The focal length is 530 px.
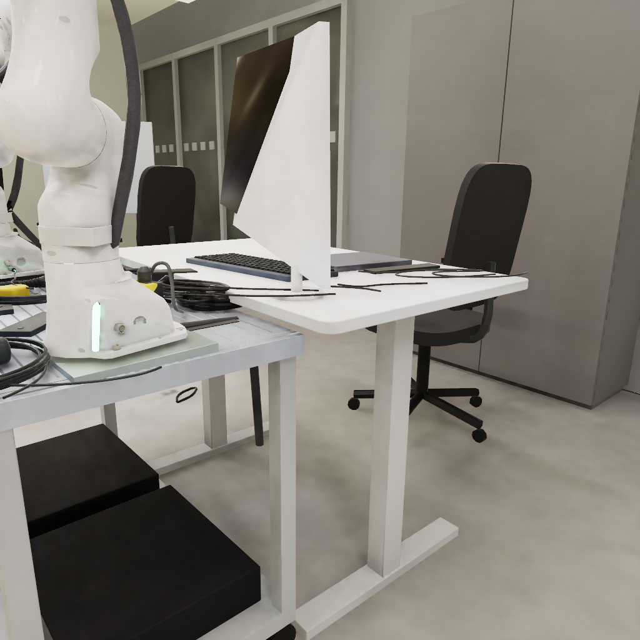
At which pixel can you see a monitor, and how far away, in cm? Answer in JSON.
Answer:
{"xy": [275, 215], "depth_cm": 108.8}

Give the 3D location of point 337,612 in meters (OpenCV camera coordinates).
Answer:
(0.042, 0.717, 1.305)

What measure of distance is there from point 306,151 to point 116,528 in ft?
3.238

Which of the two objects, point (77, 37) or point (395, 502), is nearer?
point (77, 37)

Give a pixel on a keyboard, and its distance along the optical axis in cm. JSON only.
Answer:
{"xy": [265, 270], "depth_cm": 134.8}

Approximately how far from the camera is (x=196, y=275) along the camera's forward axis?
4.415ft

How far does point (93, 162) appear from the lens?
2.637 feet

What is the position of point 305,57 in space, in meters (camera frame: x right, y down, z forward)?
(-0.026, -0.490, 0.993)

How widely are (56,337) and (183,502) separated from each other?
29.12 inches

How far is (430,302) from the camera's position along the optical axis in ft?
3.602

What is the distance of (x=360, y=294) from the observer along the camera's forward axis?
115.6cm

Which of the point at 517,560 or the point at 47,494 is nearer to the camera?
the point at 47,494

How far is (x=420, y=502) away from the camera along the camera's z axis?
179.3 centimetres

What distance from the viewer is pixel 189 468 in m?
1.986

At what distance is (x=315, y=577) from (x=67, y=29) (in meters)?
1.357

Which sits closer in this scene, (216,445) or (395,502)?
(395,502)

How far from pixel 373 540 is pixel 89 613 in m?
0.703

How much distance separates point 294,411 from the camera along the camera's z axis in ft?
3.472

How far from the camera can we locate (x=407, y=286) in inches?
48.99
